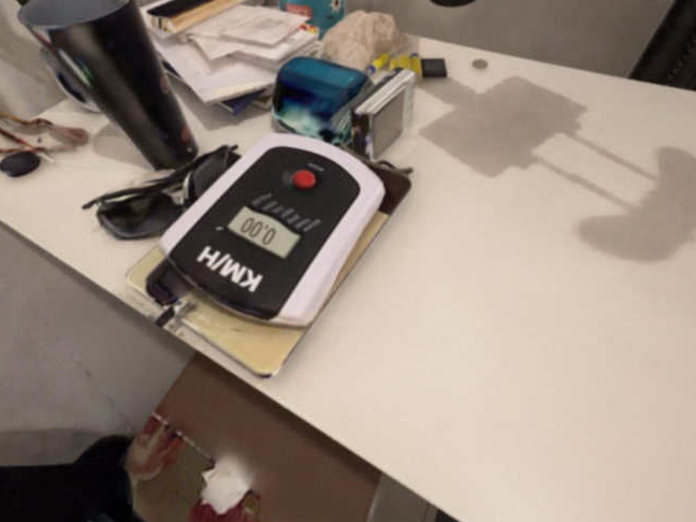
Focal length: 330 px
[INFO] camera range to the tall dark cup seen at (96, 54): 25 cm
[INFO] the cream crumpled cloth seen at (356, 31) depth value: 43 cm
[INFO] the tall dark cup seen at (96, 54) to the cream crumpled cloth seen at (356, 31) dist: 31 cm
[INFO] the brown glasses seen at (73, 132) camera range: 38 cm
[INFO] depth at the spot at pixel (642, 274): 25 cm
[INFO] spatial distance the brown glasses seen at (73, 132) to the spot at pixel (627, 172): 58 cm
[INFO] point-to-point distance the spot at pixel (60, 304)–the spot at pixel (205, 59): 46 cm
